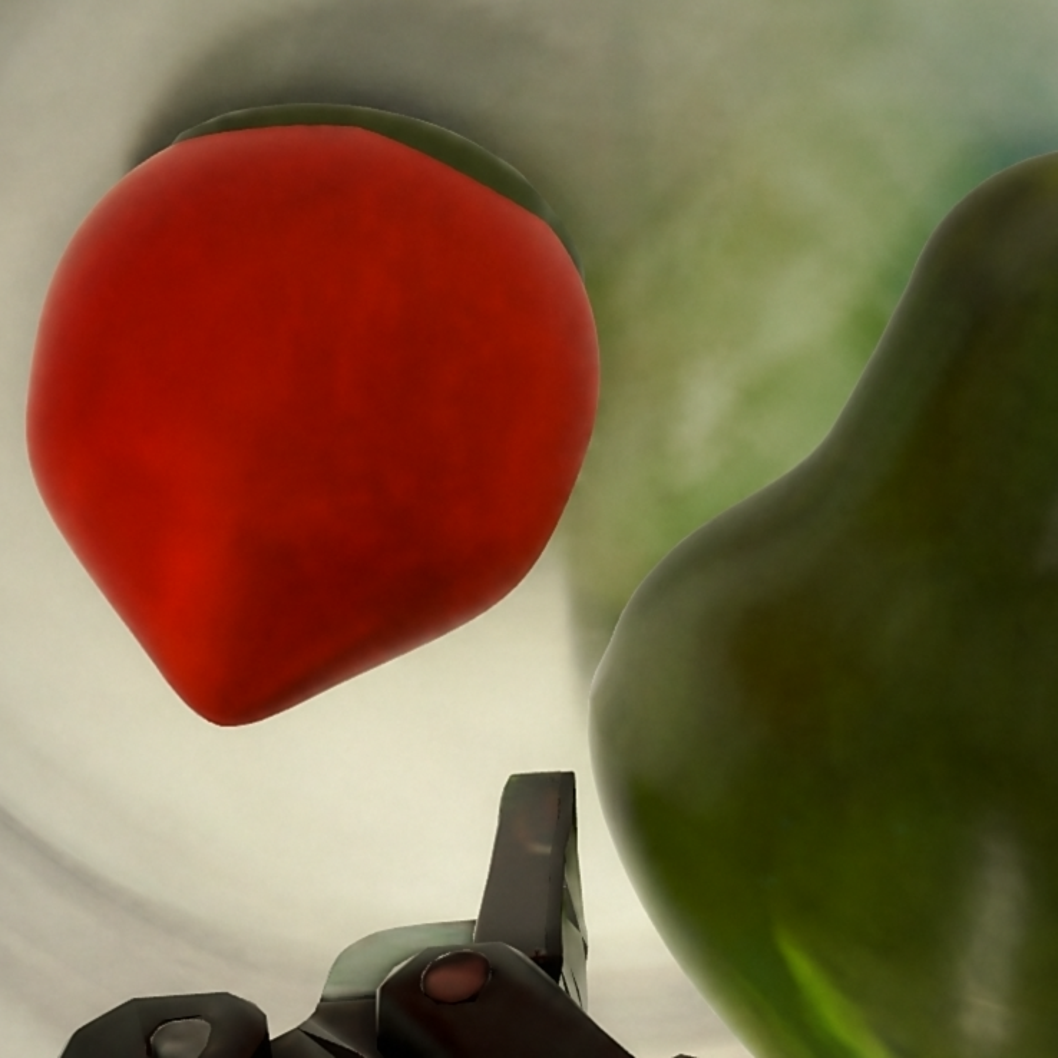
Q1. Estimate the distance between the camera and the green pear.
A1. Close to 13.0 cm.

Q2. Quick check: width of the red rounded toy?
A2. Something like 4.5 cm.

